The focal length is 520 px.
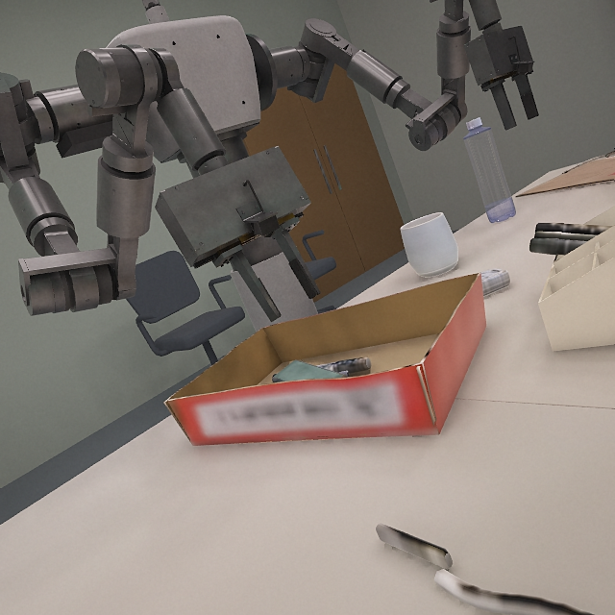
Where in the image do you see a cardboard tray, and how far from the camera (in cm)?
(395, 334), 70.6 cm

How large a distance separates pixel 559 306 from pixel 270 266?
76.7 cm

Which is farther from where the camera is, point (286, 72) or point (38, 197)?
point (286, 72)

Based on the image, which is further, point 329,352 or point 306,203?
point 329,352

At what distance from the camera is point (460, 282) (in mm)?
633

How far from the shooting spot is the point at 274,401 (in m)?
0.54

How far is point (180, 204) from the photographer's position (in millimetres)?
581

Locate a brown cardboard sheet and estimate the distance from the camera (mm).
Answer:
[583, 173], 1362 mm

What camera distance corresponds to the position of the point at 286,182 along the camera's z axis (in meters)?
0.64

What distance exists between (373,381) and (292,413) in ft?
0.35

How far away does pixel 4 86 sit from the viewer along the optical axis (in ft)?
2.85

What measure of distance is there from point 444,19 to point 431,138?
0.791ft

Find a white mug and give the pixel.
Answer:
(424,233)

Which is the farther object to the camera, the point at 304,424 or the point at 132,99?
the point at 132,99

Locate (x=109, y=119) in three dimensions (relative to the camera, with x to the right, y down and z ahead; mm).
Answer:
(-389, -368, 1027)

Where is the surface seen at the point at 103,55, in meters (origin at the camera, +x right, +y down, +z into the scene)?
(-0.216, -0.267, 0.555)

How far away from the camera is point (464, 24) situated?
1.09 meters

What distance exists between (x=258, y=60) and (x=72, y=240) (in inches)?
26.79

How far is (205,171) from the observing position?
61.8cm

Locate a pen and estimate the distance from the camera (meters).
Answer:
[346,364], 0.655 meters

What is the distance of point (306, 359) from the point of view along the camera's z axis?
78.9cm

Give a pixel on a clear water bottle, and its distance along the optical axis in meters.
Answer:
(477, 152), 1.175 meters
